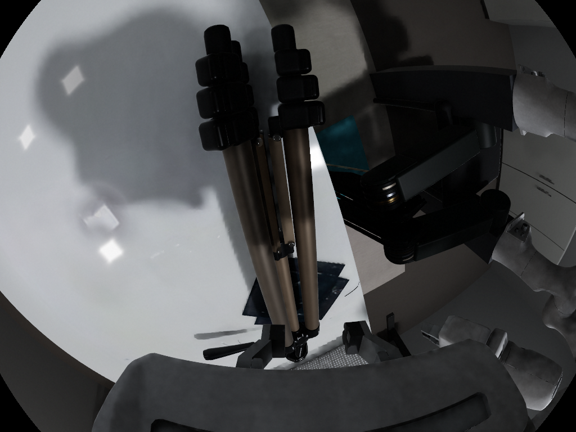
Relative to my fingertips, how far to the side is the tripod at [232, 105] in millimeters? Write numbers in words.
left fifty-one millimetres
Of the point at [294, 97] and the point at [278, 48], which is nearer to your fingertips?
the point at [294, 97]
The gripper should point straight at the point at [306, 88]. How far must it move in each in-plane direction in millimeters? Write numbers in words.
left five millimetres; up one hundred sixty-five millimetres
